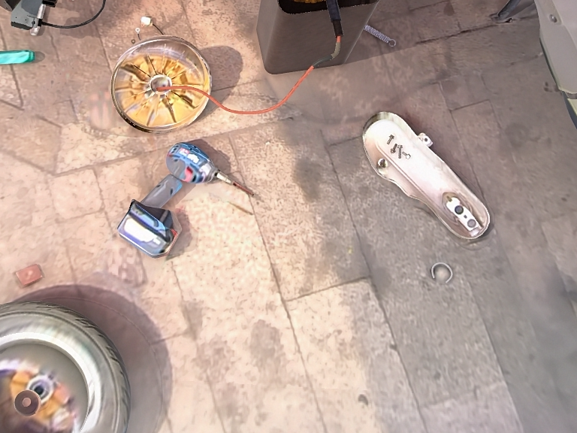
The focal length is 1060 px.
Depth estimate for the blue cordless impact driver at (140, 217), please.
About 2.19 metres.
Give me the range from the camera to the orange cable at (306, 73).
About 2.05 metres.
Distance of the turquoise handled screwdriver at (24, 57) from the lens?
About 2.29 metres.
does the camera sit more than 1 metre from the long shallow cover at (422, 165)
Yep.
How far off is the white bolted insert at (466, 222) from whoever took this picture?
About 2.34 metres.
